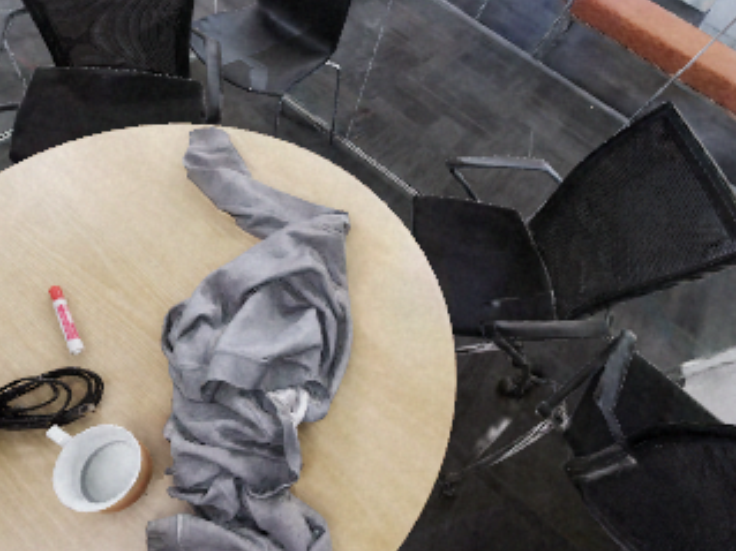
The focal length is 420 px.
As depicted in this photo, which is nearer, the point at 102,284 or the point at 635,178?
the point at 102,284

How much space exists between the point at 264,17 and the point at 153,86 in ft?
2.12

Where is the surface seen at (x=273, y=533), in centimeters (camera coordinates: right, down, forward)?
(-12.9, 33.7, 55.5)

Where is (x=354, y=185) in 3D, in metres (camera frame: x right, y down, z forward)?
(-0.038, -0.203, 0.924)

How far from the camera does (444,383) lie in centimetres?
75.7

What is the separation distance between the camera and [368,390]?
0.71 metres

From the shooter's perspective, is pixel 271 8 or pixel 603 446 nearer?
pixel 603 446

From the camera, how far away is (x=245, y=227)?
77.4 centimetres

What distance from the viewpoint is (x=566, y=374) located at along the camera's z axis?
1.79 metres

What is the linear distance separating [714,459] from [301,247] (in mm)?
794

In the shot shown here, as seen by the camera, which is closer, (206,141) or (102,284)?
(102,284)

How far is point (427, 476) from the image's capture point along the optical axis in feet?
2.21

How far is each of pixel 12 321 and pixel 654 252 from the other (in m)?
1.31

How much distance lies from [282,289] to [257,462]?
26.7 cm

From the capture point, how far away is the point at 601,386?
985 millimetres

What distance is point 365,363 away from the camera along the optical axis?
73.3 cm

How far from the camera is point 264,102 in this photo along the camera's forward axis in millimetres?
2048
